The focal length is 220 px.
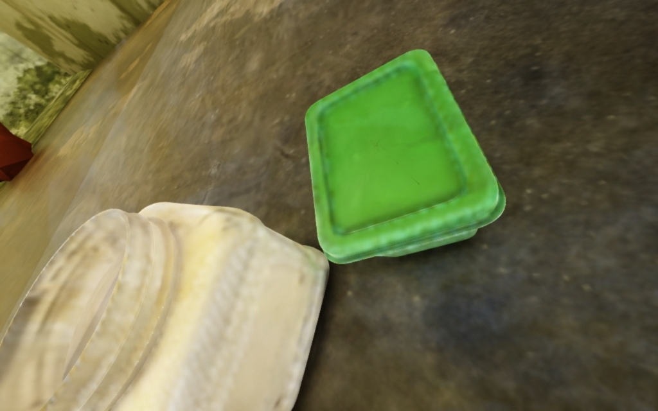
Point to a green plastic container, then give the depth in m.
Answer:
(371, 175), 0.113 m

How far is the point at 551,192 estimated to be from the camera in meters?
0.133

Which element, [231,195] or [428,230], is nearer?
[428,230]

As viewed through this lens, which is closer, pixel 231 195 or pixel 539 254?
pixel 539 254

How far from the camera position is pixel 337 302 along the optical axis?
0.163 meters

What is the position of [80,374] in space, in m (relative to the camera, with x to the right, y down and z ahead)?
(-0.074, 0.051, 0.066)

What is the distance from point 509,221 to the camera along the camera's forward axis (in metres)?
0.136

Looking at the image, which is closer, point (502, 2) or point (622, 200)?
point (622, 200)

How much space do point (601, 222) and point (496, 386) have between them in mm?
102

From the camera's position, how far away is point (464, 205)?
0.085m

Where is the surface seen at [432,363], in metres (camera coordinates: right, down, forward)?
(0.058, 0.089, 0.125)

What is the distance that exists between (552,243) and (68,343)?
0.258 m

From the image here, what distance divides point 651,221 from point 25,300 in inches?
11.86

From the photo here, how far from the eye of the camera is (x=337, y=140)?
0.433 ft

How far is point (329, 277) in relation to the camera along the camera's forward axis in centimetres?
17.3

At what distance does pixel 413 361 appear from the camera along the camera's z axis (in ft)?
0.422

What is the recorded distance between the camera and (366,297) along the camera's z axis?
0.155m

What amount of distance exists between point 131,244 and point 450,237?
5.73 inches
